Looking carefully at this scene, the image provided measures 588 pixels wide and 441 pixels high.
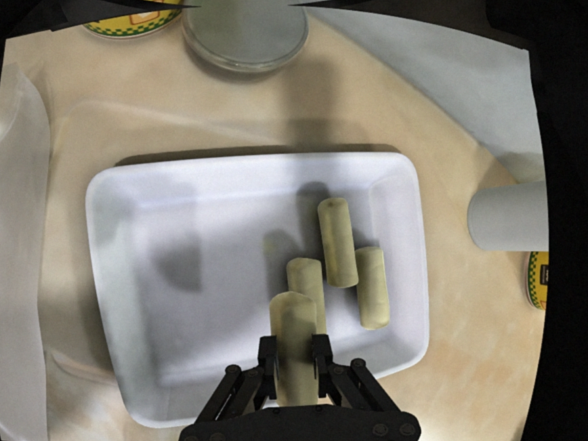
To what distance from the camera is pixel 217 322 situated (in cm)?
22.7

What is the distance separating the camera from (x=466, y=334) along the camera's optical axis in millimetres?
311

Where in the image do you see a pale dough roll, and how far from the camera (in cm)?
(372, 269), 24.8 cm

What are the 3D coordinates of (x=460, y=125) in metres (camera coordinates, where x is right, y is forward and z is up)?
(0.181, 0.320, 0.103)

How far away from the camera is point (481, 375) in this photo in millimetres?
320

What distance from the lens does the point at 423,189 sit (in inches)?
11.66

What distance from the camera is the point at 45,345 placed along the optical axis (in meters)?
0.18

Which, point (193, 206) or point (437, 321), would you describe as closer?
point (193, 206)

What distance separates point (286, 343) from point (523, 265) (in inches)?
13.86

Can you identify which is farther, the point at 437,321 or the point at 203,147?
the point at 437,321

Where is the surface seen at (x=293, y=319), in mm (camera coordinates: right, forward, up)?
(0, 161, -49)

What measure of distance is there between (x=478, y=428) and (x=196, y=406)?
1.173ft

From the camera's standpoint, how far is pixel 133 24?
19.3cm

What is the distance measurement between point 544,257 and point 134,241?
0.43m

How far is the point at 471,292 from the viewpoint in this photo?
0.31 metres

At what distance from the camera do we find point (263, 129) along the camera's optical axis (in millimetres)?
248
